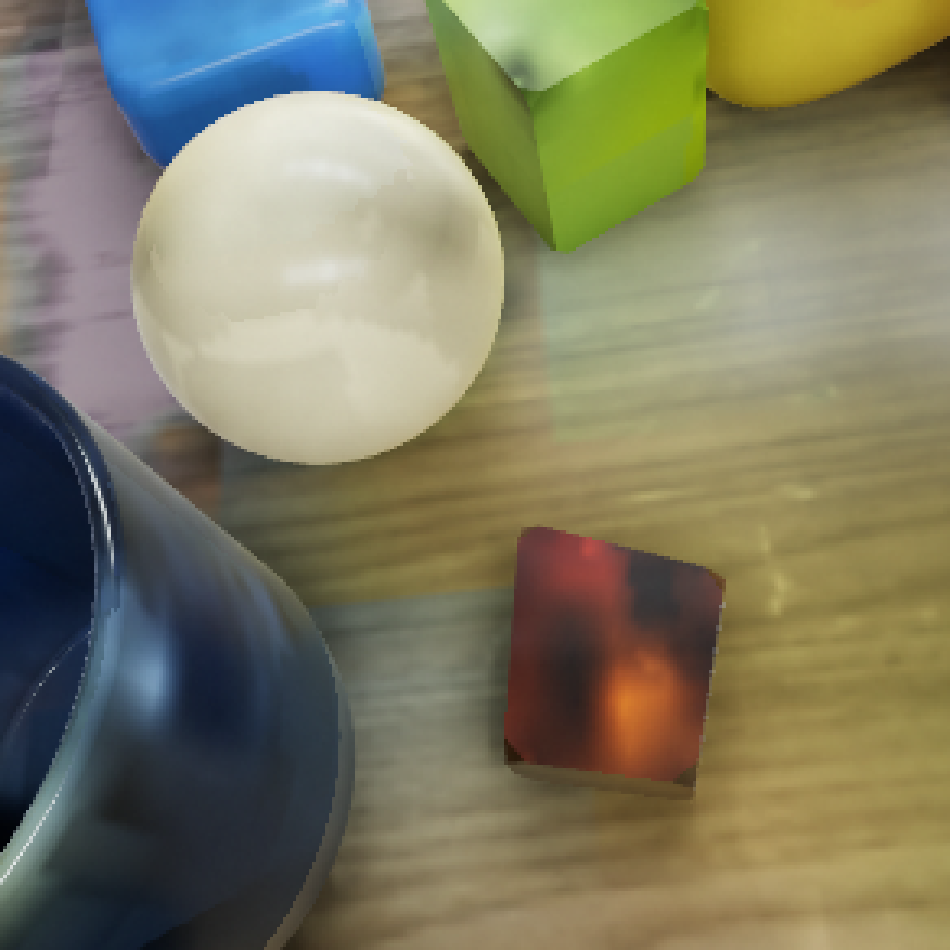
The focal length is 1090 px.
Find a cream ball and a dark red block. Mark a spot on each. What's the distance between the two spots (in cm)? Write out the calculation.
Cream ball: at (317, 291), depth: about 18.5 cm
Dark red block: at (603, 688), depth: about 19.5 cm
Offset across the image: about 8.5 cm
Depth offset = 19.5 - 18.5 = 1.0 cm
Total distance = sqrt(offset across the image^2 + depth offset^2) = sqrt(8.5^2 + 1.0^2) = 8.6 cm
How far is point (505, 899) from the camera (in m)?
0.202
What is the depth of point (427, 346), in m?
0.197
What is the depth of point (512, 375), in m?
0.247
